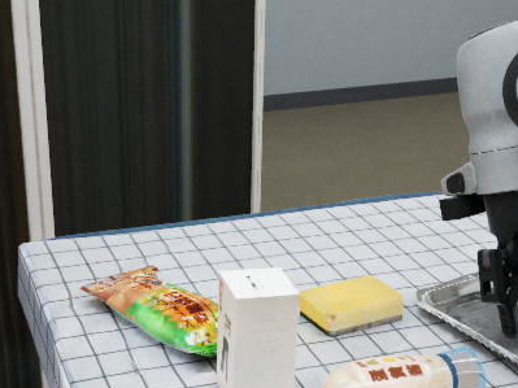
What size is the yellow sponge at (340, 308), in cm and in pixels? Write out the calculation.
True size: about 11.9 cm
Edge pixels: (302, 317), (401, 294)
Size in pixels = sqrt((401 - 302)^2 + (317 - 294)^2) = 102 px
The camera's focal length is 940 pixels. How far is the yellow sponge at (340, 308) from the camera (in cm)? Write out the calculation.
Distance from the camera = focal length * true size / size in pixels = 940 * 11.9 / 102 = 109.7 cm
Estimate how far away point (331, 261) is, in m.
1.269
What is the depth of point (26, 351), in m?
1.766
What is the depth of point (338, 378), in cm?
90.8
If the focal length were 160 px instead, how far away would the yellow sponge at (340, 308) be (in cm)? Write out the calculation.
Distance from the camera = focal length * true size / size in pixels = 160 * 11.9 / 102 = 18.7 cm
